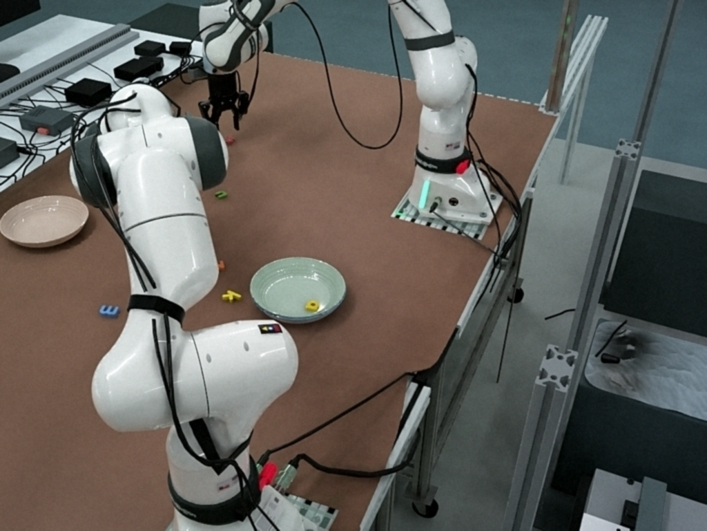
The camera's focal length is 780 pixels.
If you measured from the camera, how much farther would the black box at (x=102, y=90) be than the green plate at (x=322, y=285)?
0.71 m

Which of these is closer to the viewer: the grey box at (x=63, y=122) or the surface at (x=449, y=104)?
the surface at (x=449, y=104)

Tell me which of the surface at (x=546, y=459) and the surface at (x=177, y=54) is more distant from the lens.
the surface at (x=177, y=54)

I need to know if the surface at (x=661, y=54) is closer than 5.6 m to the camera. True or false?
true

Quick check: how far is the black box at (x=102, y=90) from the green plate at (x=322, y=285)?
1.15 m

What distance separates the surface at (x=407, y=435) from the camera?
1.36 m

